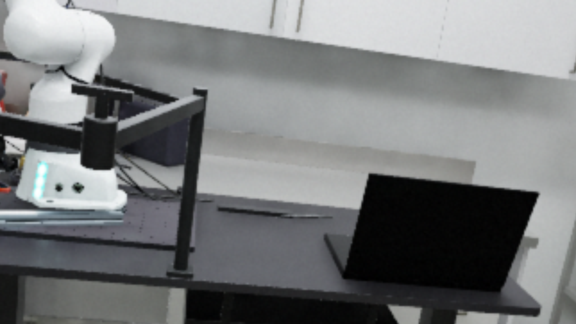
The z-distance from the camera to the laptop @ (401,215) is 1.36 m.
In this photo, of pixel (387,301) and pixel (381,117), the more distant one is pixel (381,117).
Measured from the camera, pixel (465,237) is 1.39 m away.
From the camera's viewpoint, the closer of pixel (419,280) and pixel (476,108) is pixel (419,280).
